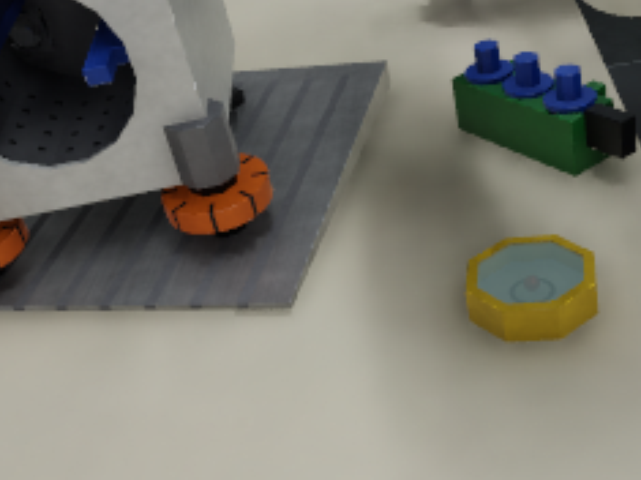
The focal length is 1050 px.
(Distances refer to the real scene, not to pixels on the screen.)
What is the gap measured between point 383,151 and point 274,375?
0.537 feet

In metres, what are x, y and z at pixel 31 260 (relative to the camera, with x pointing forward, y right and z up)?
(0.473, -0.127, -0.009)

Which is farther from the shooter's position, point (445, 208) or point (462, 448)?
point (445, 208)

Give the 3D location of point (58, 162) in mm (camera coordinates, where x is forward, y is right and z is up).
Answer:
(450, -110, 33)

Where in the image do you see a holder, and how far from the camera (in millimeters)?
(525, 135), 468 millimeters

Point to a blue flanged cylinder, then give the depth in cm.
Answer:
(568, 80), 44.1 cm

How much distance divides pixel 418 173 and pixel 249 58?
19.9 cm

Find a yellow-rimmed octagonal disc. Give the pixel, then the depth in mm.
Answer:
(522,298), 364 mm

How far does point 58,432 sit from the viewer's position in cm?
37.7

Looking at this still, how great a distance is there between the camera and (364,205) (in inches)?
18.40

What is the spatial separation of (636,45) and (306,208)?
207.2cm

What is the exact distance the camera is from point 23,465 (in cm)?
36.6

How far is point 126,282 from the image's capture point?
1.455 feet

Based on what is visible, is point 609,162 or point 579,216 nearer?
point 579,216

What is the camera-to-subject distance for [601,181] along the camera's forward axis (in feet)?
1.461

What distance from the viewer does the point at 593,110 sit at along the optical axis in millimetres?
438

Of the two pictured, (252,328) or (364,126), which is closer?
(252,328)

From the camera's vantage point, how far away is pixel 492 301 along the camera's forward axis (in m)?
0.366

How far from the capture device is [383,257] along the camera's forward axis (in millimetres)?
429

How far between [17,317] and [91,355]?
5.2 centimetres
